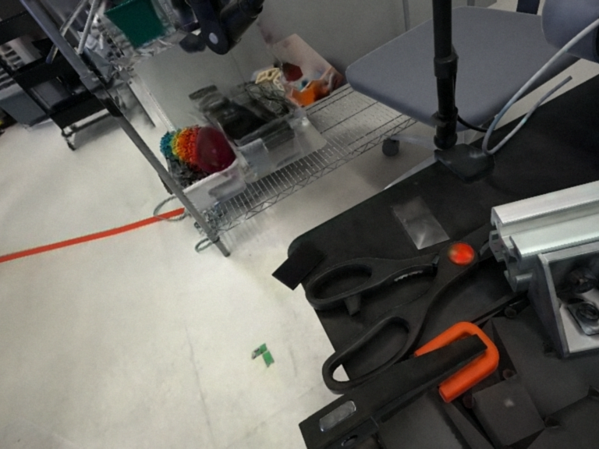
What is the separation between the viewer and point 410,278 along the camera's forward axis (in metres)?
0.24

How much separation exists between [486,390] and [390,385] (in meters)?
0.06

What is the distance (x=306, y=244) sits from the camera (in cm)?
29.5

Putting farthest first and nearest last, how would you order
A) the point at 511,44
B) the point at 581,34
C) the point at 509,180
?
the point at 511,44, the point at 509,180, the point at 581,34

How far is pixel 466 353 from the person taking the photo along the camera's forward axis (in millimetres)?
169

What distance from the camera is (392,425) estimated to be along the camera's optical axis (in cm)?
18.6

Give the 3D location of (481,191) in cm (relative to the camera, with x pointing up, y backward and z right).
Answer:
(2.7, -27.2, 14.8)

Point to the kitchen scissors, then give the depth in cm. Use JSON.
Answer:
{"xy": [461, 257], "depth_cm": 22.3}

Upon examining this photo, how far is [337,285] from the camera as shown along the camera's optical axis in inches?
10.19

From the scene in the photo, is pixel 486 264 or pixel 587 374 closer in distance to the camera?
pixel 587 374

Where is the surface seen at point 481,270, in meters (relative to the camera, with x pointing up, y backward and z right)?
(-0.031, -0.227, 0.124)

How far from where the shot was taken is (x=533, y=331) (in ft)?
0.60

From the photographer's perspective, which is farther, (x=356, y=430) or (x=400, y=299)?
(x=400, y=299)

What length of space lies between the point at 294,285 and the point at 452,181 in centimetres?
16.0

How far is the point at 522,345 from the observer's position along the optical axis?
17.8 centimetres

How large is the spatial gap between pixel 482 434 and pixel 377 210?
17.7 cm

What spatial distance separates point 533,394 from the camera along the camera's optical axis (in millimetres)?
165

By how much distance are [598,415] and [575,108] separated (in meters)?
0.27
